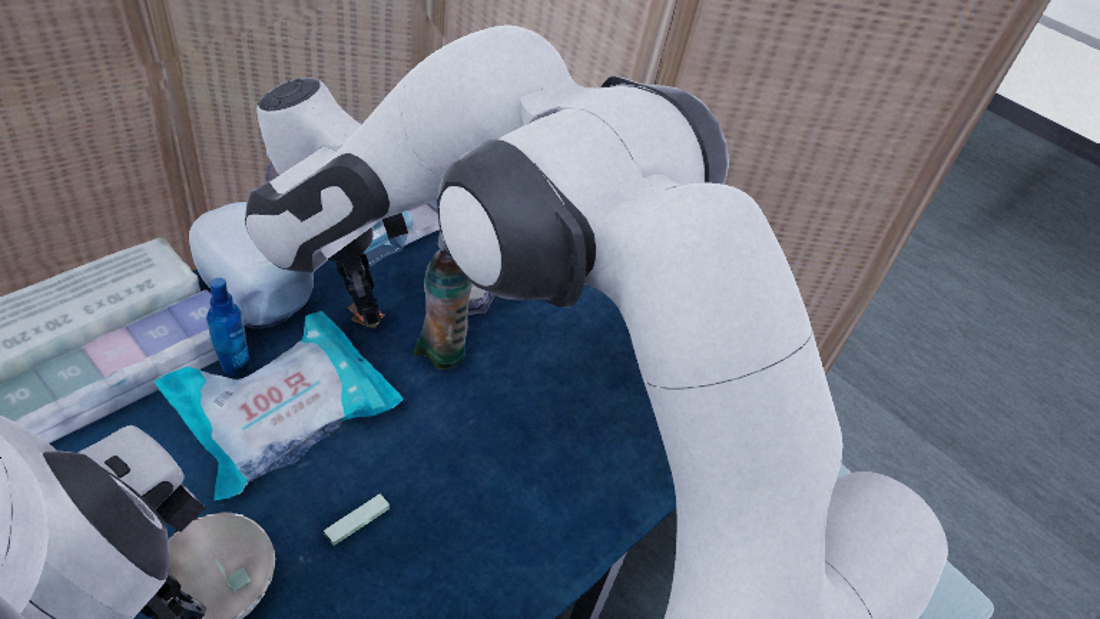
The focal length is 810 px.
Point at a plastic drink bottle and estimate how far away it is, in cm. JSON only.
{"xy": [443, 308], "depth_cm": 100.5}
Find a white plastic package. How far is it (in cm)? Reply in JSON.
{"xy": [271, 397], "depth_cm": 97.1}
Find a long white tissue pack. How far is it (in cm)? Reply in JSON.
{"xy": [45, 331], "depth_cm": 96.3}
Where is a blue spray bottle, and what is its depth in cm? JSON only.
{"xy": [234, 338], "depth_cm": 100.0}
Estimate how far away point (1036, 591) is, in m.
1.89
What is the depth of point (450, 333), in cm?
104.9
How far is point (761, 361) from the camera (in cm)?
46.6
